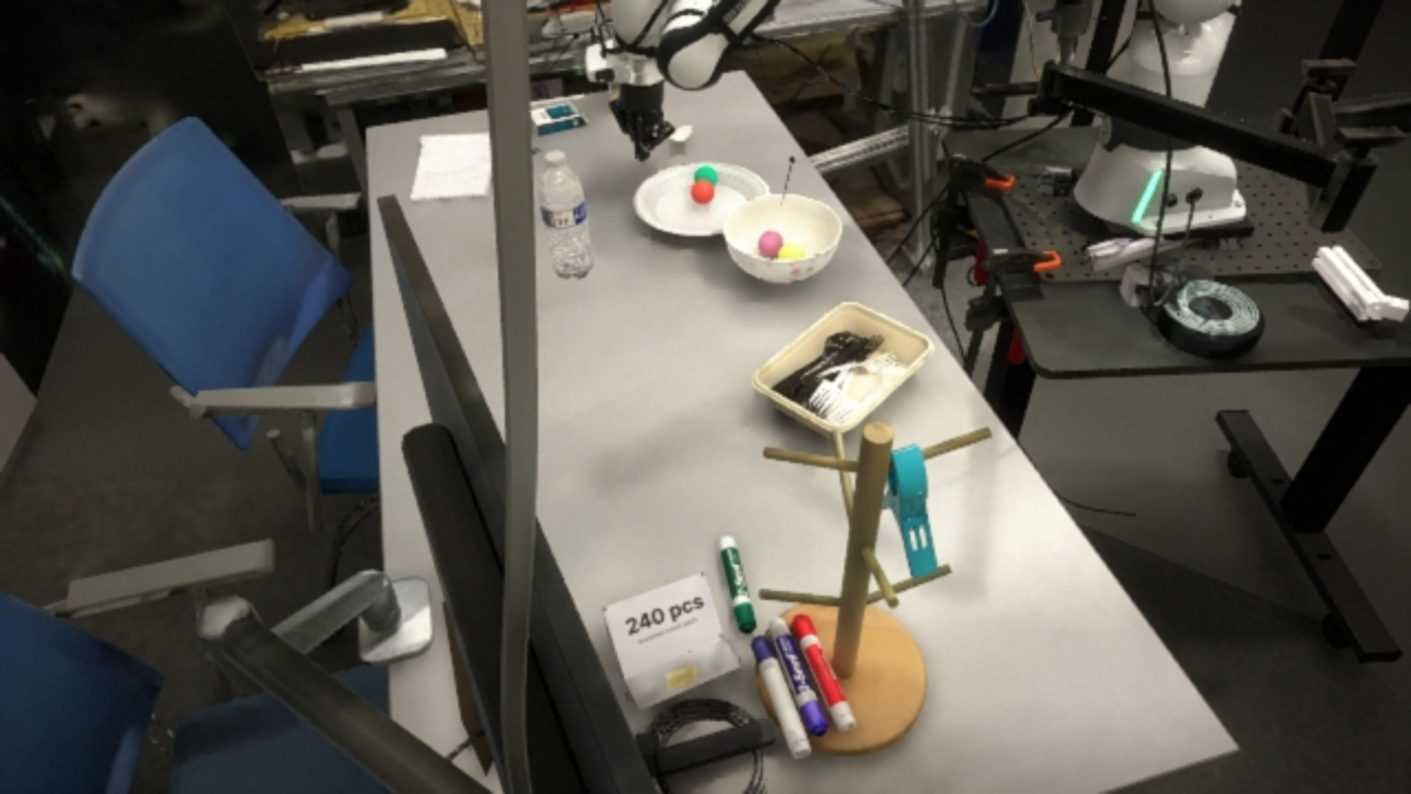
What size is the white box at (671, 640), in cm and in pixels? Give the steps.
Physical size ≈ 10.7 cm
Edge pixels: (615, 661), (718, 624)
Apparent size = √((718 − 615)² + (661 − 624)²) = 109 px
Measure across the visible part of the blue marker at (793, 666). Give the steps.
Physical size ≈ 12.5 cm
Edge pixels: (774, 617), (821, 736)
Apparent size = √((821 − 774)² + (736 − 617)²) = 128 px
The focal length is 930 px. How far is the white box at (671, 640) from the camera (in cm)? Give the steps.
Distance = focal length × physical size ÷ apparent size = 930 × 10.7 ÷ 109 = 91.3 cm
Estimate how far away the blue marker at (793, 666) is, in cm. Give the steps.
Distance = focal length × physical size ÷ apparent size = 930 × 12.5 ÷ 128 = 90.8 cm
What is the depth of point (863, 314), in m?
1.272
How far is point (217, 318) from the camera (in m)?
1.487
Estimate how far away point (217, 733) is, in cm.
121.9
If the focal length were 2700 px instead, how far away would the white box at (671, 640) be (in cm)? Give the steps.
Distance = focal length × physical size ÷ apparent size = 2700 × 10.7 ÷ 109 = 265.0 cm
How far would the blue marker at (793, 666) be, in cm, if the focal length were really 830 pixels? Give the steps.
Distance = focal length × physical size ÷ apparent size = 830 × 12.5 ÷ 128 = 81.1 cm
